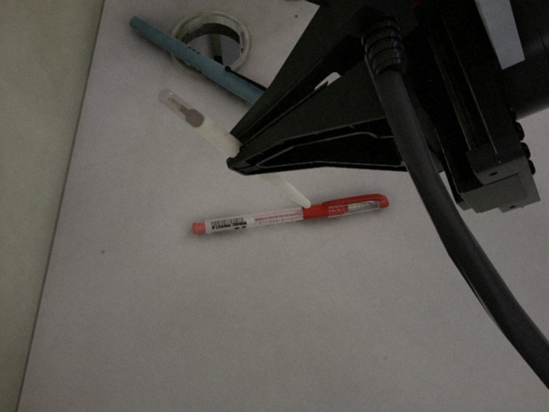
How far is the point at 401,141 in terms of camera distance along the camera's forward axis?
10.0 centimetres

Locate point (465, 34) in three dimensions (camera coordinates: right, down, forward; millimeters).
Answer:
(53, -48, 147)

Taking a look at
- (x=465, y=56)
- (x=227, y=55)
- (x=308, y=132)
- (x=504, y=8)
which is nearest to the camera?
(x=504, y=8)

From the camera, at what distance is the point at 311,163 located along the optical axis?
0.718 feet

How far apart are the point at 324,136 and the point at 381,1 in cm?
7.9

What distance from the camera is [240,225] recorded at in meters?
0.391

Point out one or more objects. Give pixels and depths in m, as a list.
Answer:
- white pen (229,149): 0.204 m
- blue pen (145,26): 0.440 m
- clear red pen (243,219): 0.390 m
- beige cable hole grommet (193,22): 0.460 m

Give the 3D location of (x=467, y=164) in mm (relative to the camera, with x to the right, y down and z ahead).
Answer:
(68, -15, 186)

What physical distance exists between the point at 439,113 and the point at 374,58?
0.075 meters

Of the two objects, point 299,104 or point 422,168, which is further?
point 299,104

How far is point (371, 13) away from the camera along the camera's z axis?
10.5cm

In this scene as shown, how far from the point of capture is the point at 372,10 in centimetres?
10.4

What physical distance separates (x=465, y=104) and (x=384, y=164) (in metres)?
0.060

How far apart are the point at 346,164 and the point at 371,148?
0.043 ft

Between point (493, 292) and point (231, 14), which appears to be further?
point (231, 14)

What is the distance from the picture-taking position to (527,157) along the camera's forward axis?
16.2 centimetres

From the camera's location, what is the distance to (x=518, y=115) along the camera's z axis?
169mm

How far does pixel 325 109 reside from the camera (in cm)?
17.2
